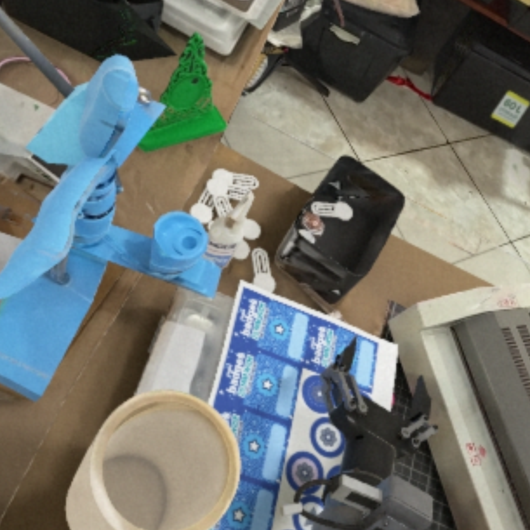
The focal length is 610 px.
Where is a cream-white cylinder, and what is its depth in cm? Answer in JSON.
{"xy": [165, 464], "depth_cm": 57.0}
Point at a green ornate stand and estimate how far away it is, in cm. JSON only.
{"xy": [186, 115], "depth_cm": 82.7}
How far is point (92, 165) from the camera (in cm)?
45.6
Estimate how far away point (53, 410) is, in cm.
63.1
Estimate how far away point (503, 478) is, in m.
0.744
